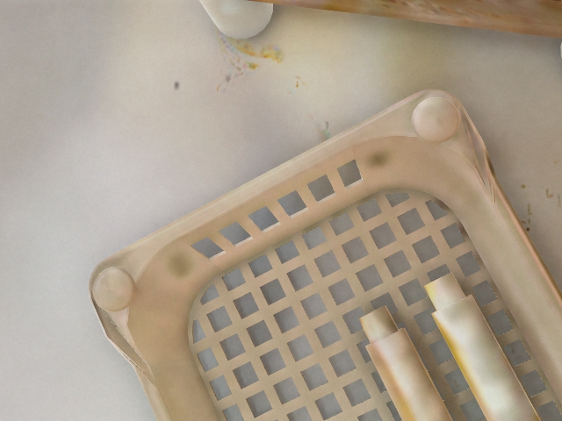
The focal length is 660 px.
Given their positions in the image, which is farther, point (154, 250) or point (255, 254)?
point (255, 254)

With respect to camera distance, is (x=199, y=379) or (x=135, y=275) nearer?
(x=135, y=275)

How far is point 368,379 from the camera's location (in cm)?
29.7

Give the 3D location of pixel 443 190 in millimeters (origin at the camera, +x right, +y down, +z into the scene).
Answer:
(72, -9, 292)

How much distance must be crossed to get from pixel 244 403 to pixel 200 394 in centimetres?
2.1

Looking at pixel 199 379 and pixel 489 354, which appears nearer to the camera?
pixel 489 354

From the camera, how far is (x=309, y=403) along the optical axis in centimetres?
30.1

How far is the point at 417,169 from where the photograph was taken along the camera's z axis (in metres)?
0.29

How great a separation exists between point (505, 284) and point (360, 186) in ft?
0.25

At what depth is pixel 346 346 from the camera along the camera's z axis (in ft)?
0.99

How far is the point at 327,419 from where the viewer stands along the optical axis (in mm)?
299

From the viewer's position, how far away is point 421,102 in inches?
10.53

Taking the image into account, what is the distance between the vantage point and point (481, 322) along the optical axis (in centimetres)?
27.6

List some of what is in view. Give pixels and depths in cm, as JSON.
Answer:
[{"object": "cream leg", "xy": [416, 402], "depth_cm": 27.4}, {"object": "cream tray", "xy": [141, 303], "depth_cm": 28.9}]

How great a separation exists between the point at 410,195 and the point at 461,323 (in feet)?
0.21

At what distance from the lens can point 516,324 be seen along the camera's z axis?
0.29m

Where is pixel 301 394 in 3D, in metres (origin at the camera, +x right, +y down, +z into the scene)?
(0.009, 0.084, 0.302)

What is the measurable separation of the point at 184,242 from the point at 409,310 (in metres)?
0.10
